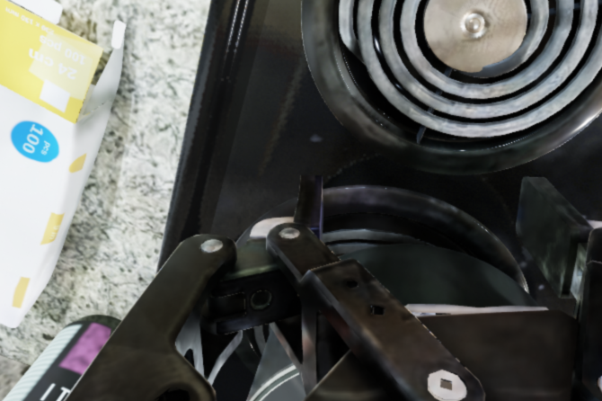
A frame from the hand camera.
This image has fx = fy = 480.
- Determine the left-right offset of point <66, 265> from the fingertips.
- Left: 0.289 m.
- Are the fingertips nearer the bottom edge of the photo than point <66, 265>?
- Nope.
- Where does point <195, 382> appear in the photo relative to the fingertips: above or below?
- Below.
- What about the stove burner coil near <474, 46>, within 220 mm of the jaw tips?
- Yep.
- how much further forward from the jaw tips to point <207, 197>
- Approximately 0.157 m.
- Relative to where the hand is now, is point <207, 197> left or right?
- Left.
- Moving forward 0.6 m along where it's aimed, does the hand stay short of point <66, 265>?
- Nope.
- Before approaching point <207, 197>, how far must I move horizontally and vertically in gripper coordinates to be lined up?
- Left: 0.121 m / down: 0.077 m.
